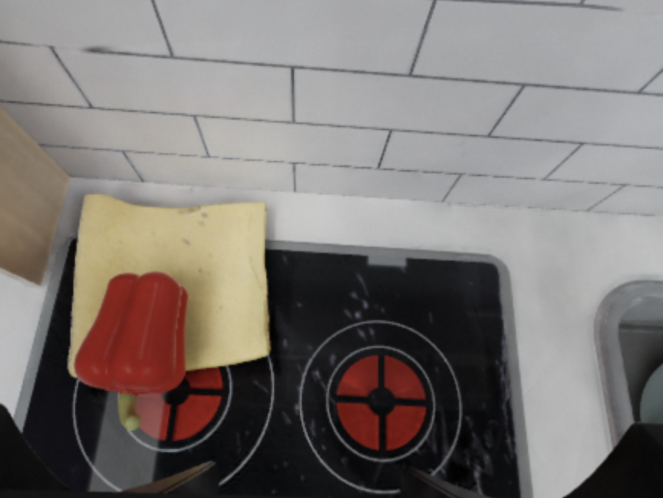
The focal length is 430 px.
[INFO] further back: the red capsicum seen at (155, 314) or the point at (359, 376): the point at (359, 376)
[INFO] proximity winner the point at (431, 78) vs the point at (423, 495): the point at (423, 495)
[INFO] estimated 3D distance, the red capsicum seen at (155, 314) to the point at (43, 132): 0.123 m
